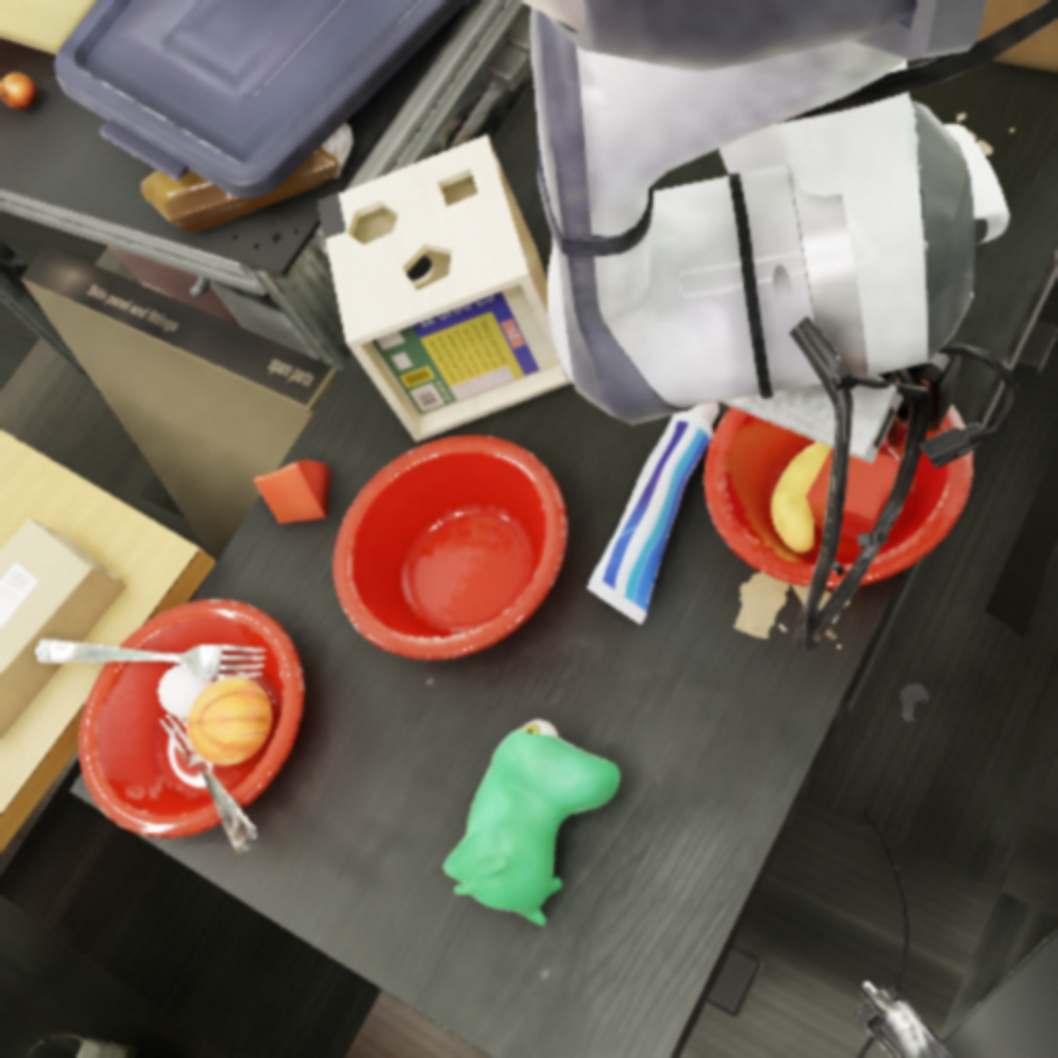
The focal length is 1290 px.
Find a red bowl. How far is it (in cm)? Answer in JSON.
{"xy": [490, 550], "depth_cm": 96.7}
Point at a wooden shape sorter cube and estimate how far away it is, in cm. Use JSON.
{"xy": [439, 325], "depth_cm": 94.7}
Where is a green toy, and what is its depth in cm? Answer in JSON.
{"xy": [517, 811], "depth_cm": 81.4}
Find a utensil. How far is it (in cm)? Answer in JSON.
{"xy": [77, 651], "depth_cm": 96.8}
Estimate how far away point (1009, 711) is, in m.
1.518
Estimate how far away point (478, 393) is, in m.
1.028
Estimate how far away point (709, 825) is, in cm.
82.8
